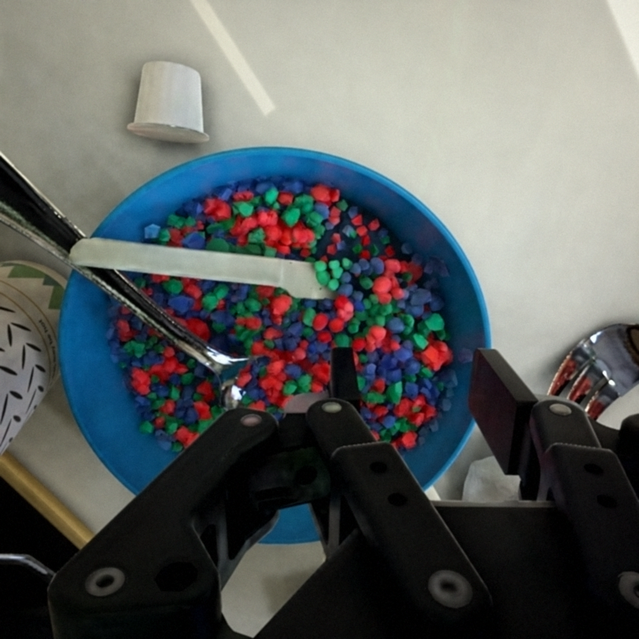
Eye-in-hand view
**Find how much the small creamer cup at (x=178, y=109) is above or below the end effector axis, per the wrist camera. Roughly is fine.**
Nudge it 8 cm up.

**My fingers vs the small creamer cup at (x=178, y=109): how far apart, left to right? Roughly is fine.**
9 cm left, more or less.

**my fingertips and the serving spoon at (x=17, y=197), less than 20 cm apart? Return a boolean.**
true

